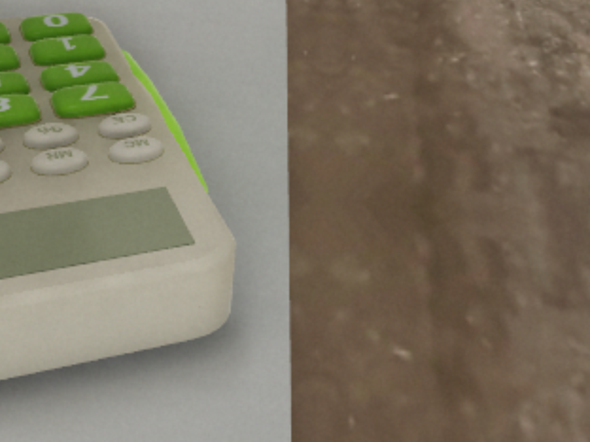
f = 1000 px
Question: how far away is the spot at (165, 271) from the camera in this shot
(in cm) A rough figure will do. Reply in plain English.
Answer: The spot at (165, 271) has a depth from the camera of 21 cm.

Question: In terms of distance to the camera, which is greater: the spot at (244, 53) or the spot at (89, 427)? Reply in plain English.
Answer: Given the spot at (244, 53) and the spot at (89, 427), the farther one from the lens is the spot at (244, 53).

Question: camera to the spot at (120, 133) distance pls
(in cm) A rough figure will do. Reply in plain English.
Answer: Relative to the camera, the spot at (120, 133) sits at a depth of 25 cm.

Question: Report the depth value at the spot at (193, 174). (in cm) A rough figure will do. Reply in plain English.
Answer: Measured from the camera, the spot at (193, 174) is 24 cm away.

Question: dist the spot at (184, 312) to the spot at (40, 142)? (in cm) A rough figure will do. Reply in plain English.
Answer: The real-world distance between the spot at (184, 312) and the spot at (40, 142) is approximately 6 cm.

